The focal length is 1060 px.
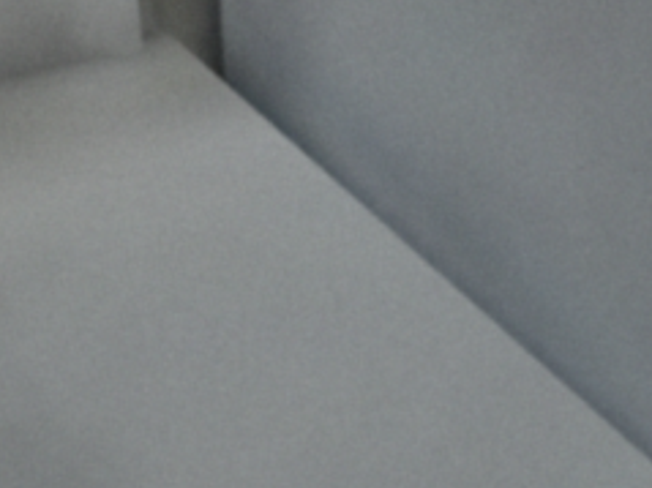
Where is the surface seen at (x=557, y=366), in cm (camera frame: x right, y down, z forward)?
(11.2, 6.0, 51.4)

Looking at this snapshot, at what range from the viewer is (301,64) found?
27.14 inches

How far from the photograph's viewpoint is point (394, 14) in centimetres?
56.7

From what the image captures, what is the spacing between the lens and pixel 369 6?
0.589 meters

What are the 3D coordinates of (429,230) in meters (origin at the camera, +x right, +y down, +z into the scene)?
(0.058, -0.007, 0.594)

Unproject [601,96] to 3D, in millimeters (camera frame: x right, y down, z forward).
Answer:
(111, -59, 435)

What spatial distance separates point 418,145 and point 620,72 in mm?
172

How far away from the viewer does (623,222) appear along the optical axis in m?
0.443

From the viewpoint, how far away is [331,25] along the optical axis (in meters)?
0.636

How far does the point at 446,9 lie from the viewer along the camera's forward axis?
0.521 meters

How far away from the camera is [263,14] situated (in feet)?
2.376

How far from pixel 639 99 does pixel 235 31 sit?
41.9cm

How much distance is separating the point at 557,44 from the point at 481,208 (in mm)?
111

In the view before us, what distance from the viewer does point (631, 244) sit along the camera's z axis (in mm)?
442

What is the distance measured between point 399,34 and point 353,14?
0.051 meters

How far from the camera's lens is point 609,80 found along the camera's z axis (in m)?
0.428
